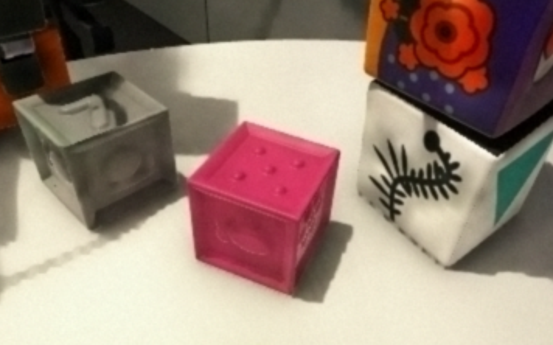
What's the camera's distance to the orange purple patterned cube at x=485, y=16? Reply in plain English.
I'd say 16.0 centimetres.
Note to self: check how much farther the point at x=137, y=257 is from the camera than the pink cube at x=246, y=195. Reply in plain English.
The point at x=137, y=257 is 3.9 centimetres farther back.
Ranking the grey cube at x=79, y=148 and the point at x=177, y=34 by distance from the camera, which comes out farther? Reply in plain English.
The point at x=177, y=34 is the more distant one.
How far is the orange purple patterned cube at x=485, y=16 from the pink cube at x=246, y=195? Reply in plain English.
They're about 11.9 centimetres apart.
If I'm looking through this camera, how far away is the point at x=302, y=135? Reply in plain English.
Looks like 31.9 centimetres.
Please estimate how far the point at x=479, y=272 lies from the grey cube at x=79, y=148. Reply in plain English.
My estimate is 20.7 centimetres.
